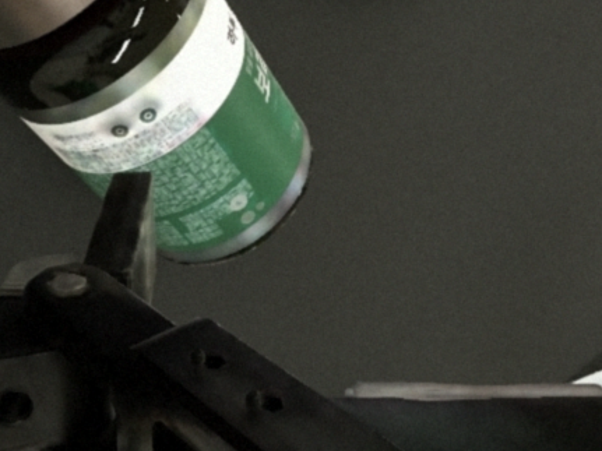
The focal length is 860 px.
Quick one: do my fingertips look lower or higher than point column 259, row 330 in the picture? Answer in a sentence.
In the picture, the fingertips appear higher than point column 259, row 330.
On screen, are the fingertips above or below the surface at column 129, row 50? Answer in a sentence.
In the image, the fingertips are below the surface at column 129, row 50.
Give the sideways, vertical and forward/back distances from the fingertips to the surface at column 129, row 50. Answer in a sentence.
Your fingertips get to the surface at column 129, row 50 if you move the hand 5.2 cm left, 1.9 cm up and 4.1 cm forward.
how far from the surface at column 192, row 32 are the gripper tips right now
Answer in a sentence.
From the fingertips, the distance to the surface at column 192, row 32 comes to 6.8 cm.
